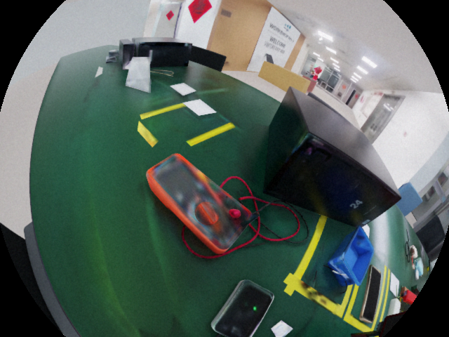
Ignore everything else; how wide is the orange multimeter located at (x=186, y=186)? Answer: 3.4 inches
What's the camera's distance to the white paper slip located at (x=205, y=108)? Answer: 21.1 inches
depth of the blue basket located at (x=343, y=260) Answer: 8.8 inches
In this picture, how far from the camera is the black computer case located at (x=314, y=158)? Answer: 10.0 inches
Find the real distance, not the image one, between the orange multimeter located at (x=186, y=186) and the blue basket located at (x=343, y=260). Answer: 13.6 inches
